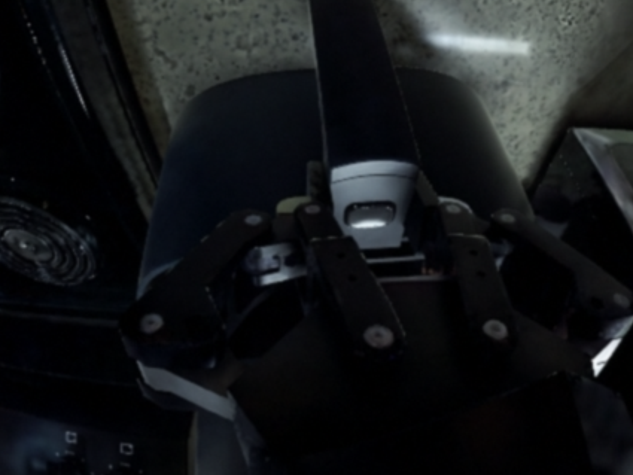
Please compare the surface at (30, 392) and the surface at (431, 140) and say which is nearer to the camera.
surface at (431, 140)

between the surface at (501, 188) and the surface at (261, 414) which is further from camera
surface at (501, 188)

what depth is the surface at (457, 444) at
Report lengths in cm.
4.3

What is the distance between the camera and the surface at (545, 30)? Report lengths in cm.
24.2

